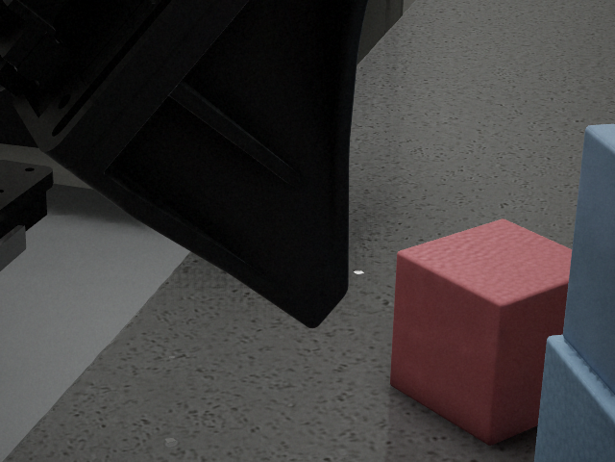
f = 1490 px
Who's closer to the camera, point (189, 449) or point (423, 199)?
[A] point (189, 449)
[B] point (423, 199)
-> [A]
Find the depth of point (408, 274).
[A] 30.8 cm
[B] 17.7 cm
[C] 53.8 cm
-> [C]
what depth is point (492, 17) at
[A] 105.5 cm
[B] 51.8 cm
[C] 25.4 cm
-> [A]
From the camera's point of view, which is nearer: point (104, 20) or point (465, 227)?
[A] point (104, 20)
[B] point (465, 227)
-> [A]
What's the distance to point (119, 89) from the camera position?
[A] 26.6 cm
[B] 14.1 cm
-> [A]
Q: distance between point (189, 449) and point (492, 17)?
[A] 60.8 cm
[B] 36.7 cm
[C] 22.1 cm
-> [A]
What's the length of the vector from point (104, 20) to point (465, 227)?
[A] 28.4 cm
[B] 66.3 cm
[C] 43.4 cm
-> [C]
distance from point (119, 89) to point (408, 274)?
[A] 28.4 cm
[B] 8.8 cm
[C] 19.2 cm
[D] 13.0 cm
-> [A]
